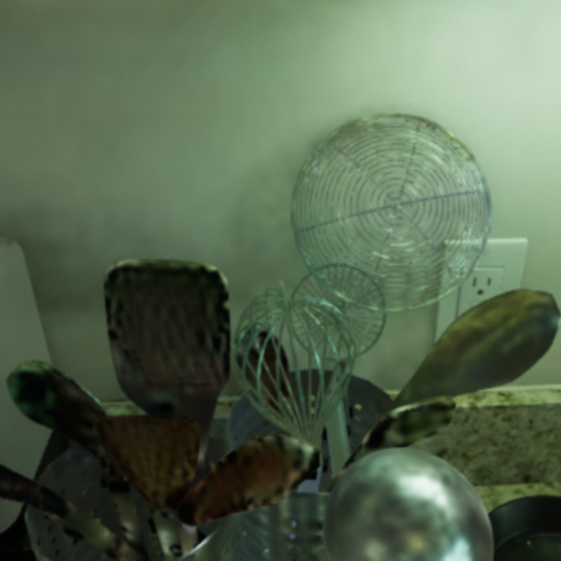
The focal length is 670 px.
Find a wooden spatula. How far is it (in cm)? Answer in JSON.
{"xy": [170, 476], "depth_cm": 38.8}
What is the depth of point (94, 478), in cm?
45.1
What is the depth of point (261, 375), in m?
0.446
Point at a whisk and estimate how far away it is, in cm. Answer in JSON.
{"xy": [285, 300], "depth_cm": 36.7}
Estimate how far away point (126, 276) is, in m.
0.381
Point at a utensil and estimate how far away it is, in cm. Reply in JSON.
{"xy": [494, 341], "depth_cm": 40.3}
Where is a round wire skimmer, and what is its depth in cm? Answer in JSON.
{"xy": [481, 247], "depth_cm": 45.9}
